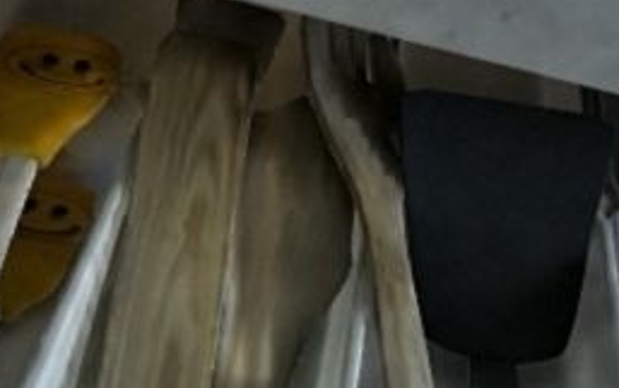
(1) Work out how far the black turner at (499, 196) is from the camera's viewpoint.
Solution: around 42.5 cm
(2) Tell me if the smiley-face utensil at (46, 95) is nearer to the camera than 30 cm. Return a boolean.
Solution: false
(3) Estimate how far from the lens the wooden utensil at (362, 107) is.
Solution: around 44.4 cm
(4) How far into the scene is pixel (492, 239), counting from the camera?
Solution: around 42.2 cm
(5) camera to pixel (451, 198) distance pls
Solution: around 42.2 cm
